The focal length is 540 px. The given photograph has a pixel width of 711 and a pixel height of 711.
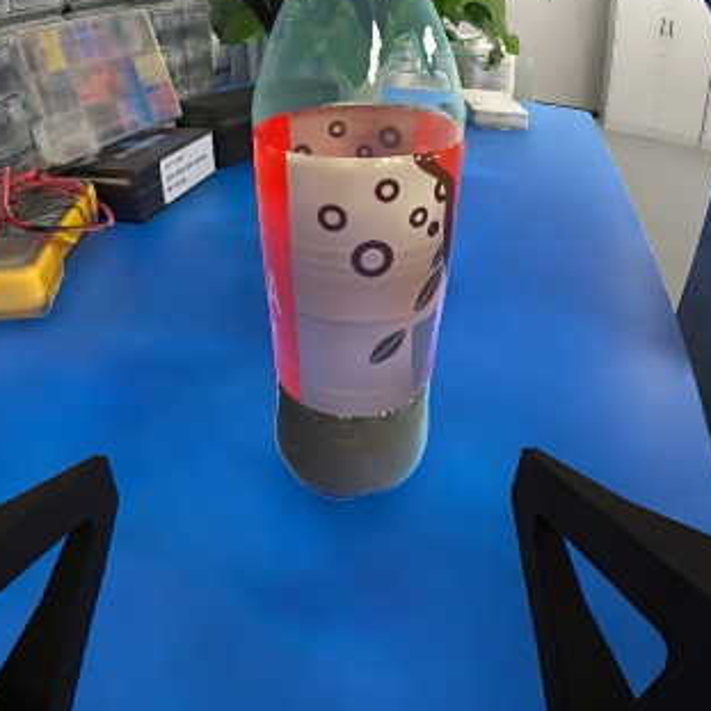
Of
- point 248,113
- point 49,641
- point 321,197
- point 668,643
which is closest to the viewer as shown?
point 668,643

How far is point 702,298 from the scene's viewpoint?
37.6cm

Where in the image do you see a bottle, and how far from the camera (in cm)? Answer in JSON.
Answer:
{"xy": [337, 200], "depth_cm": 13.6}

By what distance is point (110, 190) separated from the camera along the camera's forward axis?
1.397 feet

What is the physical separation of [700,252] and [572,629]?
413 millimetres

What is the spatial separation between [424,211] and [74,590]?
0.411 feet

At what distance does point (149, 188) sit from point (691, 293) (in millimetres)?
478

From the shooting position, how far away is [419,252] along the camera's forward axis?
15.1cm

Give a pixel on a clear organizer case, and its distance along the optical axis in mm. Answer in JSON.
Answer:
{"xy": [83, 90], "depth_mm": 408}

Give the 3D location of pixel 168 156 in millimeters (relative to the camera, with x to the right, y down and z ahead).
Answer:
(-169, -179, 448)

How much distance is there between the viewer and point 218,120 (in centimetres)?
52.0

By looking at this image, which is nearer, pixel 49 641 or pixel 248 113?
pixel 49 641

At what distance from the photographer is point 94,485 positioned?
0.101 m

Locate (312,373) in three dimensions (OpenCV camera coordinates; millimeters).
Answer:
(-14, 6, 179)

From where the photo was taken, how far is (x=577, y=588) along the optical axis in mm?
95

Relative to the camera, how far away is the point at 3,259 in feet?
0.986

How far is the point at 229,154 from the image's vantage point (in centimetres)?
54.9

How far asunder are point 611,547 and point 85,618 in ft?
0.321

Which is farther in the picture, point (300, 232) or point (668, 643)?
point (300, 232)

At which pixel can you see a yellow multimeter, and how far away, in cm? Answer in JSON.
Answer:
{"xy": [19, 268], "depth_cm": 29.3}
